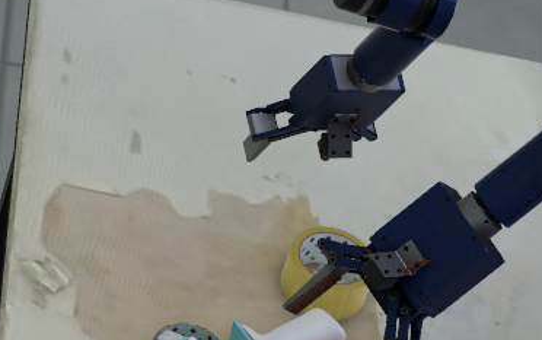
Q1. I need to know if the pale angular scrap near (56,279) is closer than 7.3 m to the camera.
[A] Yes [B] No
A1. A

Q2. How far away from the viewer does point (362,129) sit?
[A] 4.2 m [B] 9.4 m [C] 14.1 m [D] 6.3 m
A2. A

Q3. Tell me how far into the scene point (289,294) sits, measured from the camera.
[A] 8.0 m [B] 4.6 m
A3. B

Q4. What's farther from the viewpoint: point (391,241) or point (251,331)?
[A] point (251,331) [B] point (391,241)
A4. A

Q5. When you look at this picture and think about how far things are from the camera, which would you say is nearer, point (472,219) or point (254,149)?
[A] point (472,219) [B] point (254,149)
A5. A

